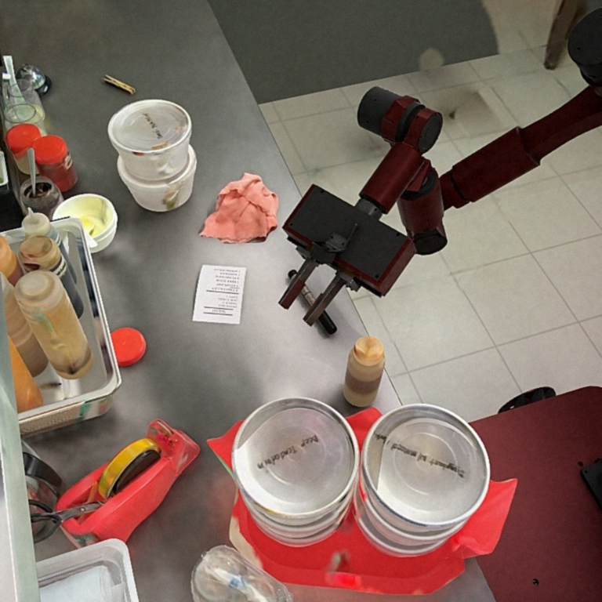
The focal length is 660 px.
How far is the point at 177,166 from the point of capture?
118.2cm

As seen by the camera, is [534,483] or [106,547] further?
[534,483]

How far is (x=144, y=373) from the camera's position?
1058 millimetres

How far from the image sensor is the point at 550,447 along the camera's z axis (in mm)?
1552

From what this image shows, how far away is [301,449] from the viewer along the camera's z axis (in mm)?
750

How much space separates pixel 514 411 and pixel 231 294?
0.835m

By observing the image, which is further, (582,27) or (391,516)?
(582,27)

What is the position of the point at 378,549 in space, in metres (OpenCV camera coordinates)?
(0.105, 0.338, 0.901)

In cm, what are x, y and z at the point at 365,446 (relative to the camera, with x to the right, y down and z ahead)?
(7.3, 16.3, 74.6)

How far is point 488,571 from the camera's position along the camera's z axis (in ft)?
4.564

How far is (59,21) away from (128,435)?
1.103m

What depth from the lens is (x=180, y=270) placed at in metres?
1.176

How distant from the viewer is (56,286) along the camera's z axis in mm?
890

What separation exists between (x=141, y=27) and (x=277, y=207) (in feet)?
2.179

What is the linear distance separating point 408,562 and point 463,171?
24.32 inches

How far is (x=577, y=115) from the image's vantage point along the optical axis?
1004 millimetres

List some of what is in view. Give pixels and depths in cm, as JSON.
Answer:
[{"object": "pink cloth rag", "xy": [255, 217], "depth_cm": 121.3}, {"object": "white paper receipt", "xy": [221, 296], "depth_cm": 113.4}, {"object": "red tape dispenser", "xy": [144, 462], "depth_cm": 87.8}, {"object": "white lidded food container", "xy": [150, 166], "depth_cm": 114.9}]
